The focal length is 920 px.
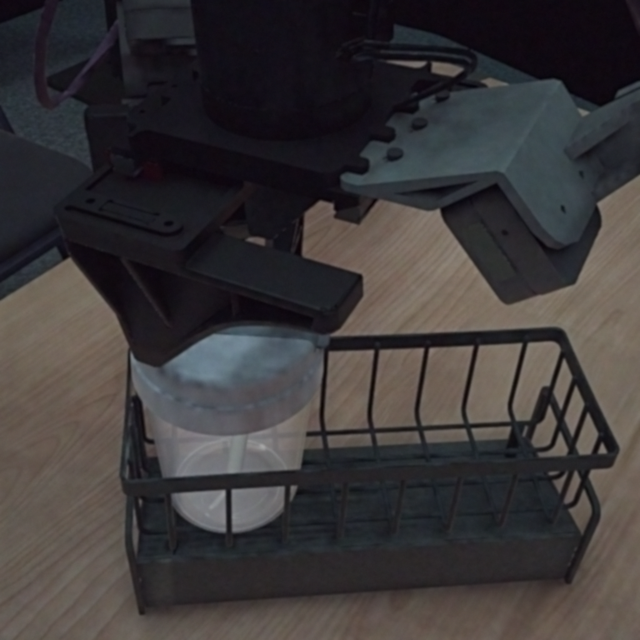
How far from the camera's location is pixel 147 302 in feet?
1.081

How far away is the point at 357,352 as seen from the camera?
2.029ft

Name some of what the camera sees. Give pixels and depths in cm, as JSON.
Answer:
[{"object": "dark green wire basket", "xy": [521, 531], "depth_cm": 46.6}]

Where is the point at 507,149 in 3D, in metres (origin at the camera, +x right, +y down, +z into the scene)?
(0.052, -0.047, 0.256)

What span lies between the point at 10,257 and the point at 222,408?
0.678 metres

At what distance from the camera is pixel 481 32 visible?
191.6 centimetres

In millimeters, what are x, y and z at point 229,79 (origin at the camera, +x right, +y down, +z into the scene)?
(-27, -73, 279)

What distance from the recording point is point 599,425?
443 mm

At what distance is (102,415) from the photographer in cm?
56.4

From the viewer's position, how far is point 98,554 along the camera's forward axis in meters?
0.489

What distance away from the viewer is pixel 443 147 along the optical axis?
272mm

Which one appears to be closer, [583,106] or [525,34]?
[525,34]

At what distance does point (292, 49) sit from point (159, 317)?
113 mm

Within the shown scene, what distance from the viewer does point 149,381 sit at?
381mm

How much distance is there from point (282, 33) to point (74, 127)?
1.850 metres

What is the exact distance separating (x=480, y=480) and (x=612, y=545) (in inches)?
3.69

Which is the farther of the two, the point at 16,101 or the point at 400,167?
the point at 16,101

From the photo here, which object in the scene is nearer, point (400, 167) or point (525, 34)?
point (400, 167)
